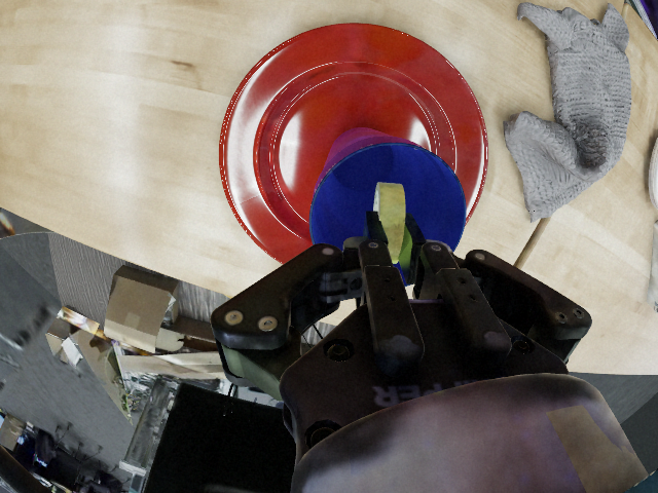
Query: How far to the left or right of where the gripper is pointing is the grey cloth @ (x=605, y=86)? Use cm. Number only. Count left as positive.
Result: -28
Query: The grey cloth - up or down from the tool axis in the wrist image?
Result: up
Query: how far is the grey cloth in front of gripper along the direction its pointing
Use cm. Number only.
Result: 14
